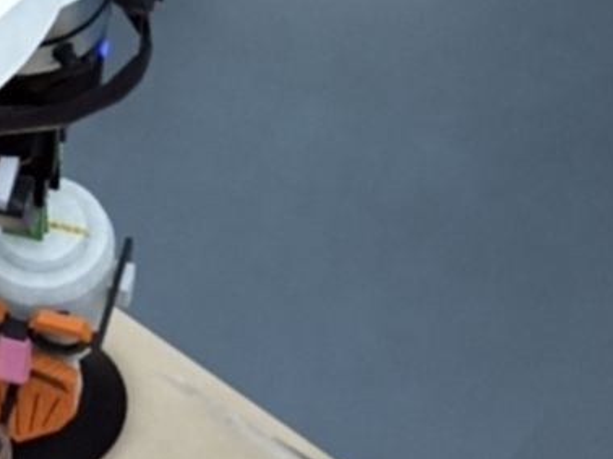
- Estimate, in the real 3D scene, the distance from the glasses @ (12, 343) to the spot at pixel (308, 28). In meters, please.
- approximately 1.49 meters
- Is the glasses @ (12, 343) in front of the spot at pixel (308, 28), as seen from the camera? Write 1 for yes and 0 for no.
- 1
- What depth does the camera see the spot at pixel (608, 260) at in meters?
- approximately 3.02 meters
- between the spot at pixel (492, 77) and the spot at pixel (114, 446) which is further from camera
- the spot at pixel (492, 77)
